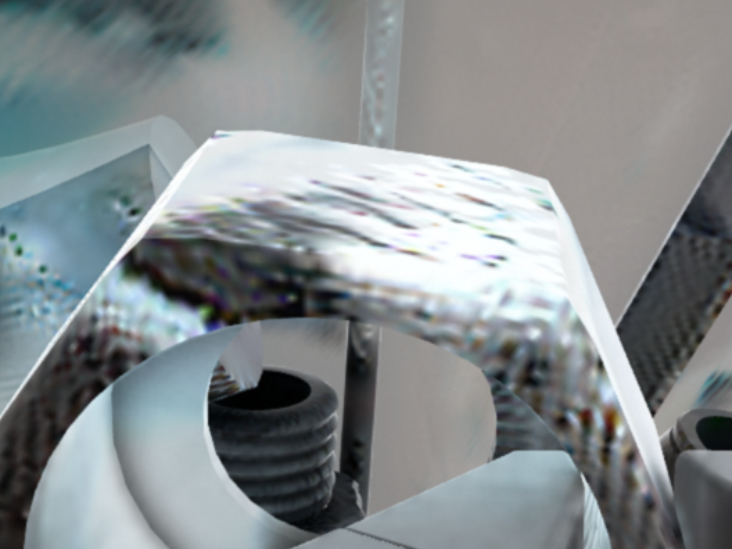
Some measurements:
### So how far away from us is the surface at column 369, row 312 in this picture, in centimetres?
9.0

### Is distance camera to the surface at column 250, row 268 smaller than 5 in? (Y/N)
Y

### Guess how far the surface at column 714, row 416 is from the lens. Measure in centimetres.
18.8

